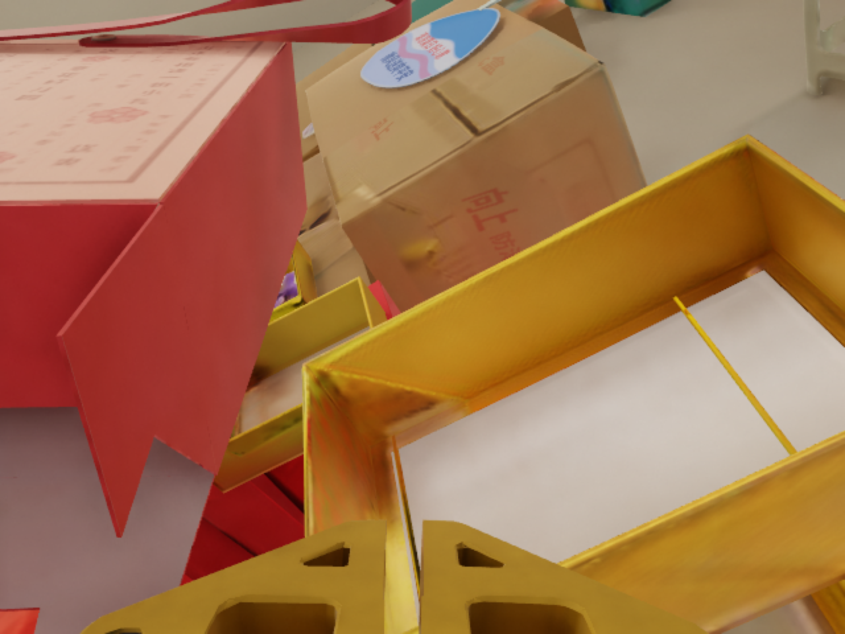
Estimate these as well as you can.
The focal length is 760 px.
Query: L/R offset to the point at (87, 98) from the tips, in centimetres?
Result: left: 6.9 centimetres
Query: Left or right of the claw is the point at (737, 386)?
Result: right
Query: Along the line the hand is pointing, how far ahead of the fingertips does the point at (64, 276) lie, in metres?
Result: 0.038 metres
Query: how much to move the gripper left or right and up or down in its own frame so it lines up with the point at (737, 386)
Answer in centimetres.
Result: right: 10.1 centimetres; down: 6.3 centimetres
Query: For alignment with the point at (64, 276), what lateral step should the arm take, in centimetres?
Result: left: 5.3 centimetres
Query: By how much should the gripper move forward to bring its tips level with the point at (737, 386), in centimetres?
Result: 12.8 centimetres
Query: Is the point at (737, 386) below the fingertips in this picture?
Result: no
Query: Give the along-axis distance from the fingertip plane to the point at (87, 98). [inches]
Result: 3.8 inches
